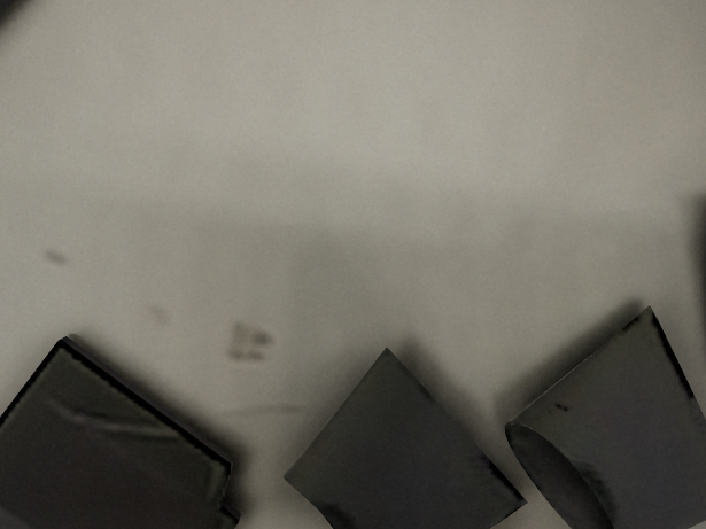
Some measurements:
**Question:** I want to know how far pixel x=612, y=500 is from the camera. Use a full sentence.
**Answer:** Seen from the camera, pixel x=612, y=500 lies at a depth of 14.7 cm.

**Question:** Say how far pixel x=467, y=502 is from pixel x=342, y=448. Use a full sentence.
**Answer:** A straight line from pixel x=467, y=502 to pixel x=342, y=448 would be 2.9 cm long.

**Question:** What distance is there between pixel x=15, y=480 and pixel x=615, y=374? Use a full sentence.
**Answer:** The distance from pixel x=15, y=480 to pixel x=615, y=374 is 12.6 cm.

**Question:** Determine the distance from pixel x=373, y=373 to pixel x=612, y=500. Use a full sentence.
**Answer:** The vector from pixel x=373, y=373 to pixel x=612, y=500 has a length of 5.2 cm.

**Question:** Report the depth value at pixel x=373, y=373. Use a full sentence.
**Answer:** Looking through the camera, pixel x=373, y=373 is about 15.5 cm away.

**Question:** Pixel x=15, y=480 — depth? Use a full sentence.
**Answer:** Pixel x=15, y=480 sits 16.3 cm from the camera.

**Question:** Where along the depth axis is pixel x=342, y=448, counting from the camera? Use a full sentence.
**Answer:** The image puts pixel x=342, y=448 at a depth of 14.9 cm.

